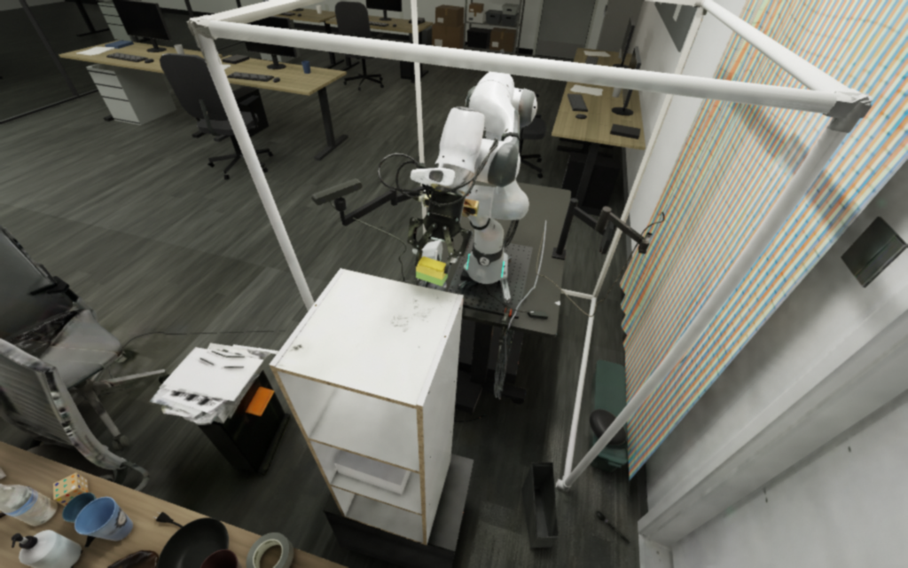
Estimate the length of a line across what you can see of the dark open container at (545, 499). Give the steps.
Actual size ≈ 37.2 cm
Opposite edges: (536, 462), (542, 547)
Apparent size = √((542 − 536)² + (547 − 462)²) = 85 px
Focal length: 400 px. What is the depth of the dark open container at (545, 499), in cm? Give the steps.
Distance from the camera = focal length × actual size / apparent size = 400 × 37.2 / 85 = 175.1 cm
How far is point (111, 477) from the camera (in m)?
1.44
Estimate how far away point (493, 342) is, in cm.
233.3
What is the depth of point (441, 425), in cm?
102.8
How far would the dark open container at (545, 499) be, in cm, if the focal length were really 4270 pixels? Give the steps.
Distance from the camera = focal length × actual size / apparent size = 4270 × 37.2 / 85 = 1868.8 cm
